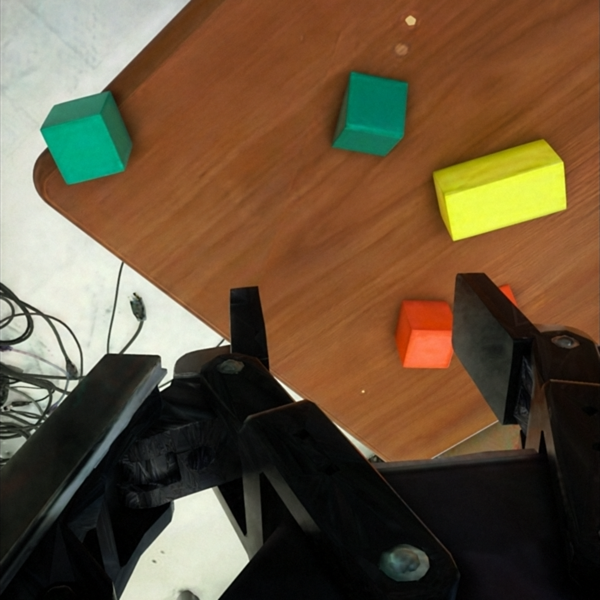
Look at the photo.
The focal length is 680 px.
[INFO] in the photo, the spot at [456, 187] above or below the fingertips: above
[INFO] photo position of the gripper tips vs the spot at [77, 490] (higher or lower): higher
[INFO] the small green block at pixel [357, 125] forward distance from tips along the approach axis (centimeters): 16.9
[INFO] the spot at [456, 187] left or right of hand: right
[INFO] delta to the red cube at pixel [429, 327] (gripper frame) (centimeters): right: 8.2; down: 10.3; forward: 18.8
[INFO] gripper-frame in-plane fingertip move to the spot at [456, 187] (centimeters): right: 8.4; down: 1.5
